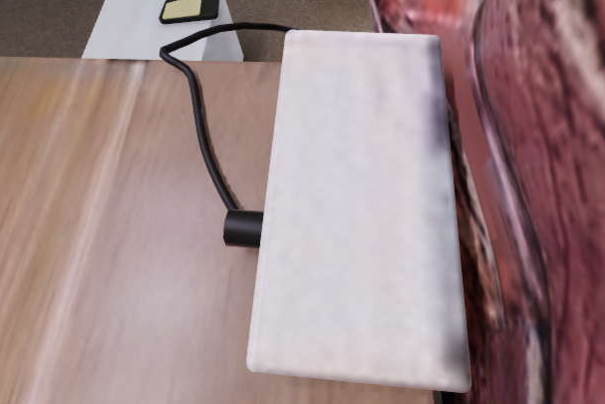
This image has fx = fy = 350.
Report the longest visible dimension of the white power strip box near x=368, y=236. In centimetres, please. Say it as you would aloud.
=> fourteen centimetres
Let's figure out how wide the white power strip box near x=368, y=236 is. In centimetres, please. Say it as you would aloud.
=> seven centimetres
